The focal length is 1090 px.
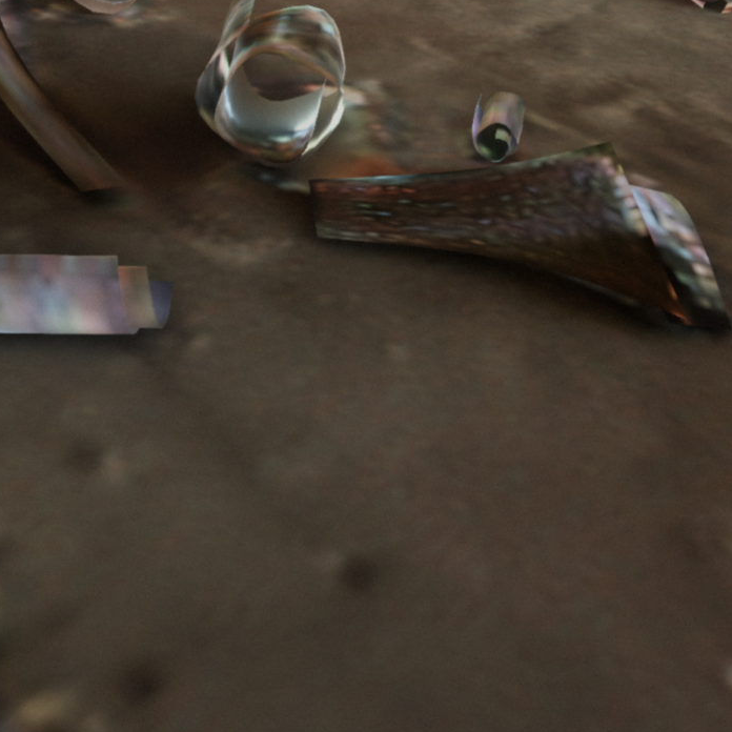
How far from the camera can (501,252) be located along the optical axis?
144mm

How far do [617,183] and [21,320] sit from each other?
79 millimetres

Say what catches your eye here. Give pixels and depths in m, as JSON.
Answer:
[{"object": "curled shaving", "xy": [259, 138], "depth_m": 0.163}]

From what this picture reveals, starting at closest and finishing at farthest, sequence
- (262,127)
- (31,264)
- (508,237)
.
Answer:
(31,264) < (508,237) < (262,127)

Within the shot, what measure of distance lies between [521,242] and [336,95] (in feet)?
0.166

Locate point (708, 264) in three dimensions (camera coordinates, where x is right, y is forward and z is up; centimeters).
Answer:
(4.3, 13.7, 1.3)

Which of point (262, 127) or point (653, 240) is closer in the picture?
point (653, 240)

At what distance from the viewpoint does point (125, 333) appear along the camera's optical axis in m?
0.128

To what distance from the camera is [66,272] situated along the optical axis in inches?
4.93

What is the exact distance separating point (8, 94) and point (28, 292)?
0.159 ft

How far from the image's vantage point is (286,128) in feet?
0.548

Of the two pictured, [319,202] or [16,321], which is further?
[319,202]

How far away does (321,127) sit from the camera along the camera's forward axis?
17.2cm

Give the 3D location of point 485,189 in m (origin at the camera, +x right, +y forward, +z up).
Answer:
(0.017, 0.154, 0.025)

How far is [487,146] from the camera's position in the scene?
172 mm

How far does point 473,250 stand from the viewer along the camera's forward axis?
145 millimetres

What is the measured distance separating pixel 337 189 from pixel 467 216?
0.77 inches

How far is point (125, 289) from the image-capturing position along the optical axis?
4.95 inches
